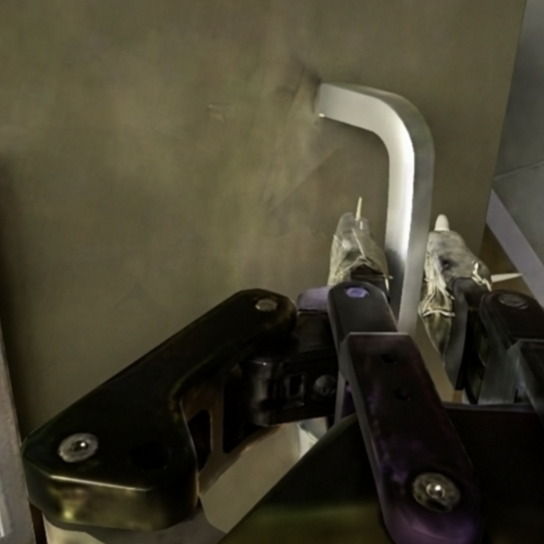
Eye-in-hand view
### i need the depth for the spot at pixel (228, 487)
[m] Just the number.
0.185

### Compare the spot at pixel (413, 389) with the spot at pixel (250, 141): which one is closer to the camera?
spot at pixel (413, 389)

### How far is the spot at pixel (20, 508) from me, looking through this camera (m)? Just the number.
0.134

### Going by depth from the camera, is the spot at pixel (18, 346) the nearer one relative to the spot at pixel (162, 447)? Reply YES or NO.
NO

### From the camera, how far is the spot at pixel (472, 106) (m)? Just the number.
0.208

